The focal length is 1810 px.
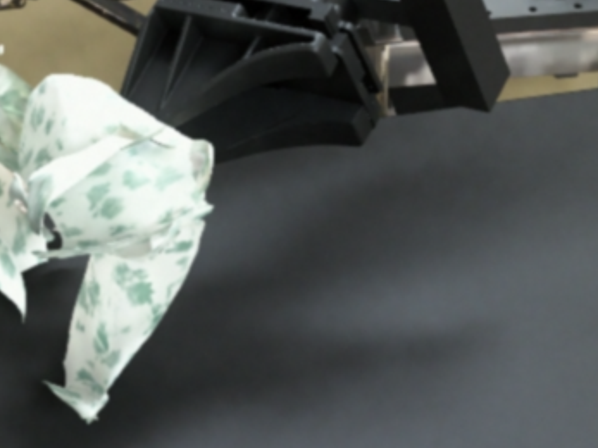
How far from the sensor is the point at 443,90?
0.882 meters

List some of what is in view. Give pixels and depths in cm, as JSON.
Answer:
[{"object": "white cloth", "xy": [97, 197], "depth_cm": 84.3}]

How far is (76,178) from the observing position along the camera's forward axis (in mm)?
802

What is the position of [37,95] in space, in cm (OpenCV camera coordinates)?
(-12.6, -6.2, 86.8)

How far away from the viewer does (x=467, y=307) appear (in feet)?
3.108

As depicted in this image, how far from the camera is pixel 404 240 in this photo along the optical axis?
0.997 m

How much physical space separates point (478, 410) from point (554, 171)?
0.218 meters

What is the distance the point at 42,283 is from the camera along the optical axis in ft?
3.171

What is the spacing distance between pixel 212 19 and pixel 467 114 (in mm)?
286

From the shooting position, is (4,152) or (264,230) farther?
(264,230)

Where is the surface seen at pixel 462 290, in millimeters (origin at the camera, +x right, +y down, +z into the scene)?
(87, 35, 959)

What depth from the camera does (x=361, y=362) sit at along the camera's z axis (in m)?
0.911

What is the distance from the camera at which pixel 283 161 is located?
1.062 meters

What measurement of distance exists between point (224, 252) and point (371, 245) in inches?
3.16

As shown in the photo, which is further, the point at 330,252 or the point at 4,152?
the point at 330,252

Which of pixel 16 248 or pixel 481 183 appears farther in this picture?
pixel 481 183

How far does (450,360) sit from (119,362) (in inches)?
6.91

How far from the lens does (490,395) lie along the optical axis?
890 millimetres
